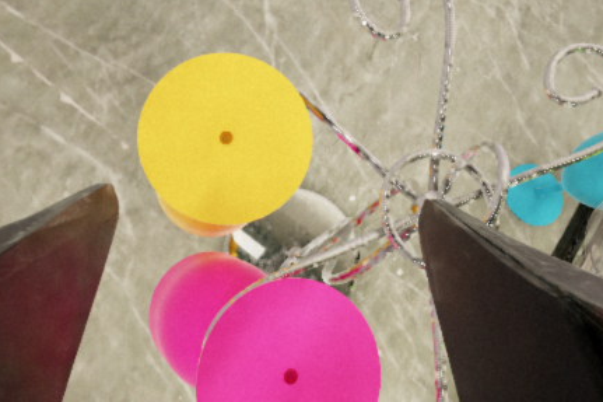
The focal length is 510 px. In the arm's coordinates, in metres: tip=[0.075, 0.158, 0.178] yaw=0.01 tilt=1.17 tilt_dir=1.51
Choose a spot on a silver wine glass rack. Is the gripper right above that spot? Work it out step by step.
Silver wine glass rack: pixel (280, 240)
Going straight down, the gripper lands at: (213, 253)
Offset right in the image ≈ 0.079 m
Offset up in the image ≈ 0.030 m
Image right, in the arm's axes = (cos(yaw), sin(yaw)) = (cos(0.01), sin(0.01)) = (1.000, 0.010)
Image up, in the arm's axes = (-sin(yaw), cos(yaw)) = (-0.010, 1.000)
Move = offset right × image right + offset up × image up = 0.079 × (1.000, 0.010) + 0.030 × (-0.010, 1.000) = (0.079, 0.031) m
New position = tip + move = (0.075, 0.158) + (0.079, 0.031) = (0.154, 0.189) m
Distance to move = √(0.079² + 0.031²) = 0.085 m
Lined up (within 0.02 m)? 0.085 ≥ 0.02, so no
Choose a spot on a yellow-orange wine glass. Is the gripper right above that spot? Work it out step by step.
Yellow-orange wine glass: pixel (234, 136)
Going straight down, the gripper lands at: (213, 253)
Offset right in the image ≈ -0.003 m
Offset up in the image ≈ 0.039 m
Image right, in the arm's axes = (cos(yaw), sin(yaw)) = (cos(0.01), sin(0.01)) = (1.000, 0.010)
Image up, in the arm's axes = (-sin(yaw), cos(yaw)) = (-0.010, 1.000)
Move = offset right × image right + offset up × image up = -0.003 × (1.000, 0.010) + 0.039 × (-0.010, 1.000) = (-0.003, 0.039) m
New position = tip + move = (0.075, 0.158) + (-0.003, 0.039) = (0.072, 0.197) m
Distance to move = √((-0.003)² + 0.039²) = 0.039 m
Lined up (within 0.02 m)? 0.039 ≥ 0.02, so no
